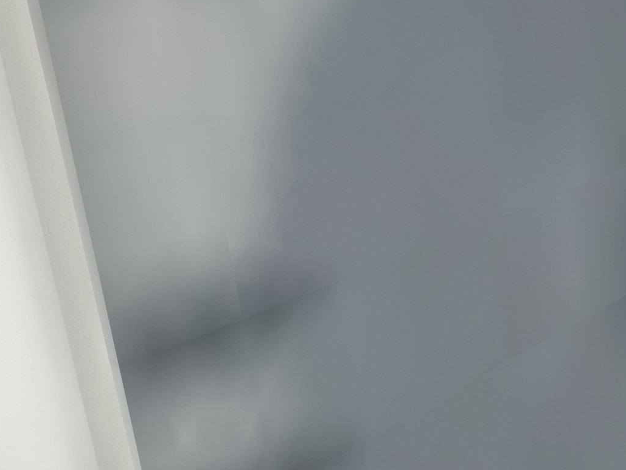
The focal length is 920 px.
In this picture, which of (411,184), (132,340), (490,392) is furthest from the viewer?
(490,392)

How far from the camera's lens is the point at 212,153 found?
2.644 m

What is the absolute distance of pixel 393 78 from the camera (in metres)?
3.123

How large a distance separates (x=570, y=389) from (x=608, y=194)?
0.860 metres

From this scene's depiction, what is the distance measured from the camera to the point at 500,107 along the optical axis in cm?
351.1

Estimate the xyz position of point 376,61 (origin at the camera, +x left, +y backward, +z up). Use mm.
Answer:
(-212, -3067, 575)

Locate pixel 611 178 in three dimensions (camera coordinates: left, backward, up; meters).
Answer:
(-1.295, -4.036, 0.245)

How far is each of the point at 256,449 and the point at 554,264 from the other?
1612 millimetres

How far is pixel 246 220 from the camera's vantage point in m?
2.734

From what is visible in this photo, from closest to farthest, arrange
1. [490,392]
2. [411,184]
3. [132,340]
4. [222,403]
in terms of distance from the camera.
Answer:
[132,340]
[222,403]
[411,184]
[490,392]

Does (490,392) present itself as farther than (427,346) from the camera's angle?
Yes

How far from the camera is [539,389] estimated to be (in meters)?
3.744

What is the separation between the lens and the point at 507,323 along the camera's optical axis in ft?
11.778

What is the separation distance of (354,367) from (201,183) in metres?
0.859

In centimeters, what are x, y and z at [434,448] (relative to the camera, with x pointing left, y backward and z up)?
(-43.6, -333.2, -76.9)

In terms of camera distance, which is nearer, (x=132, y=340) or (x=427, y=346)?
(x=132, y=340)

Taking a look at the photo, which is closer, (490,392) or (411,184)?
(411,184)

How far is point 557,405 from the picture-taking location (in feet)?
12.577

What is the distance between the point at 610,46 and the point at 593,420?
161.6cm

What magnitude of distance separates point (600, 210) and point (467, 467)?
1.289 m

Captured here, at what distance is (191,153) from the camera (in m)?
2.596

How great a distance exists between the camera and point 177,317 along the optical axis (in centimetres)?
258.7

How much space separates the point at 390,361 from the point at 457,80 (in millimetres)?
1039
